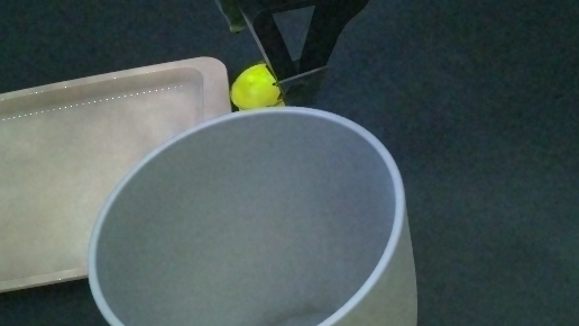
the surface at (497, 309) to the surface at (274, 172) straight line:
11.8 centimeters.
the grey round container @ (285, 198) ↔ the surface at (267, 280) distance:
4.6 centimeters.
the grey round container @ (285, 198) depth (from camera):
52.0 centimeters.
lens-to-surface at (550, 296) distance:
52.7 centimeters.
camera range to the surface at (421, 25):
67.1 centimeters.
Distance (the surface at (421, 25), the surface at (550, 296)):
20.2 centimeters.
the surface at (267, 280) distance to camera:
54.4 centimeters.
